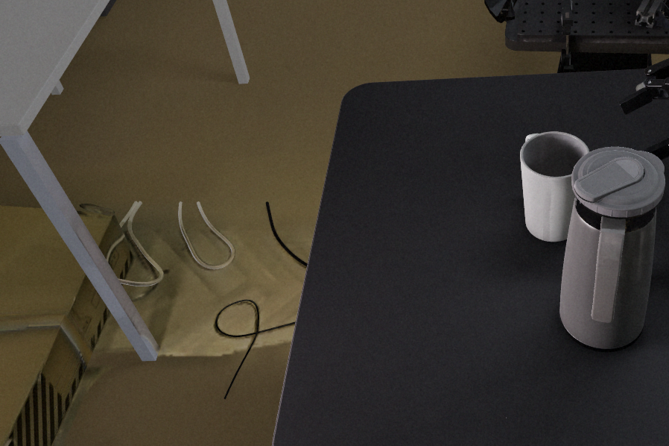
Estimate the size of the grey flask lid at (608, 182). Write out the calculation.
True span ≈ 8.7 cm
Endpoints: (571, 182), (665, 182)
Span in pixels = 665 − 571 = 94 px
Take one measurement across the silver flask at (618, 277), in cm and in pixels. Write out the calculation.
True span ≈ 9.1 cm
Endpoints: (562, 270), (650, 281)
Span in pixels = √((650 − 562)² + (281 − 270)²) = 89 px
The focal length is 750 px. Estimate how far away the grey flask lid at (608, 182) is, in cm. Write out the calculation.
Depth = focal length × true span / span in pixels = 750 × 8.7 / 94 = 69.4 cm
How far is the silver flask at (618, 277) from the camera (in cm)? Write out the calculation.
Depth = focal length × true span / span in pixels = 750 × 9.1 / 89 = 76.7 cm
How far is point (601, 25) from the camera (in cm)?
131.5
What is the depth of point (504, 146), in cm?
112.5
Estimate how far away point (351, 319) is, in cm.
93.2
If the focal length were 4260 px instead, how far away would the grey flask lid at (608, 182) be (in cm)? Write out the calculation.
Depth = focal length × true span / span in pixels = 4260 × 8.7 / 94 = 394.3 cm
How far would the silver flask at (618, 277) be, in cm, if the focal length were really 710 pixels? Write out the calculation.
Depth = focal length × true span / span in pixels = 710 × 9.1 / 89 = 72.6 cm
